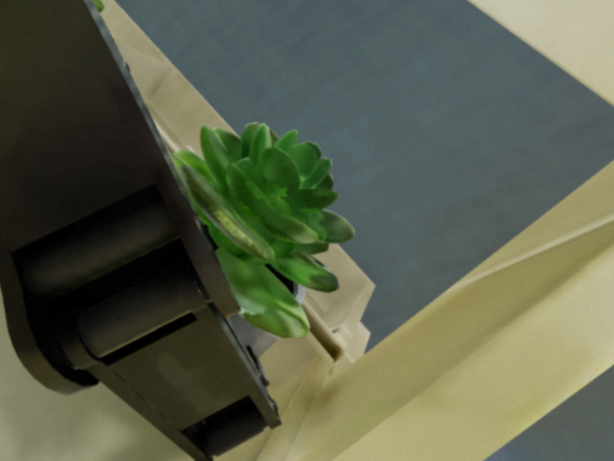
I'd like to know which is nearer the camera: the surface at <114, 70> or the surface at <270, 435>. The surface at <114, 70>
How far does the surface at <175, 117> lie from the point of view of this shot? 312 millimeters
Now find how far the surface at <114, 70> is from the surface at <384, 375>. 98 millimeters
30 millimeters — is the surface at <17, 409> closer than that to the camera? No
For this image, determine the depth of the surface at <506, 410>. 83 millimeters
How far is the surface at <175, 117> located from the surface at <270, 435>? 290 millimeters
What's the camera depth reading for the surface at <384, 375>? 106 millimeters
